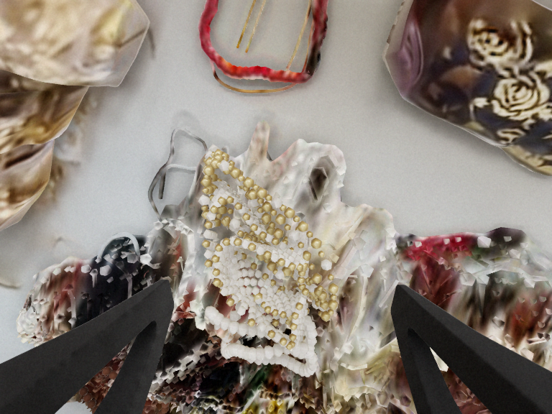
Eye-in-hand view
the spot at pixel (249, 274) distance from lens - 14.5 centimeters
distance camera to the red bead necklace seen at (205, 43) - 14.9 centimeters
the spot at pixel (111, 305) distance from viewpoint - 16.8 centimeters
spatial distance the red bead necklace seen at (205, 43) to the spot at pixel (21, 25) - 7.6 centimeters
the spot at pixel (21, 25) vs the spot at pixel (41, 151) farther - the spot at pixel (41, 151)
lens-to-spot at pixel (77, 86) distance - 15.0 centimeters
